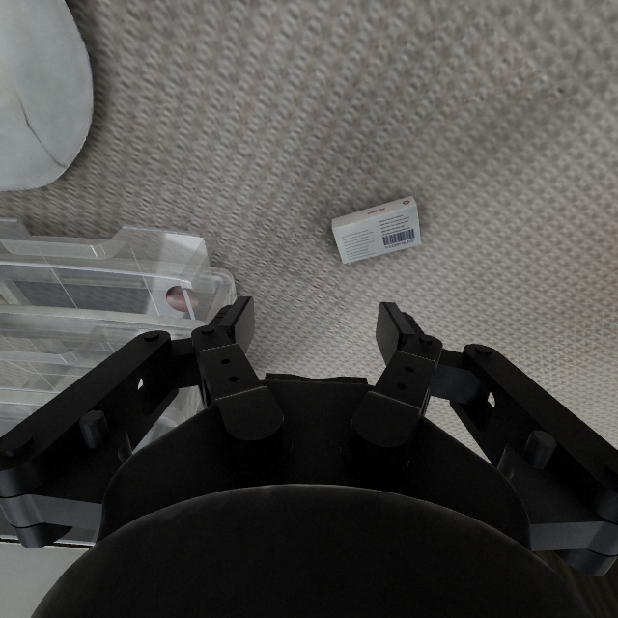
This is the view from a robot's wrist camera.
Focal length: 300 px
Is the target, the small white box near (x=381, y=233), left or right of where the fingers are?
To bring the tool in line with the small white box near (x=381, y=233), nudge it right.
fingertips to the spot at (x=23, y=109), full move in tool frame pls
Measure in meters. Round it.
The hand-frame displacement from the fingertips to the spot at (x=23, y=109) is 0.17 metres left, 0.10 metres up and 0.06 metres forward.
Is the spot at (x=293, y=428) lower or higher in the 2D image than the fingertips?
In the 2D image, the spot at (x=293, y=428) appears lower than the fingertips.
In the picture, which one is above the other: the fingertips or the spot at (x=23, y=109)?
The spot at (x=23, y=109) appears above the fingertips in the picture.
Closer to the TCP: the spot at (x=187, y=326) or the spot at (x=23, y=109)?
Looking at the spot at (x=187, y=326) and the spot at (x=23, y=109), the one closer to the robot's fingers is the spot at (x=187, y=326).
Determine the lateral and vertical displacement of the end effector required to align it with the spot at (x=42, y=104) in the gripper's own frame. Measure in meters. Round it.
Aligning the claw with the spot at (x=42, y=104) in gripper coordinates takes 0.16 metres left and 0.10 metres up.
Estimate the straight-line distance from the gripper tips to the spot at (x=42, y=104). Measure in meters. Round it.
The spot at (x=42, y=104) lies roughly 0.20 metres from the fingertips.
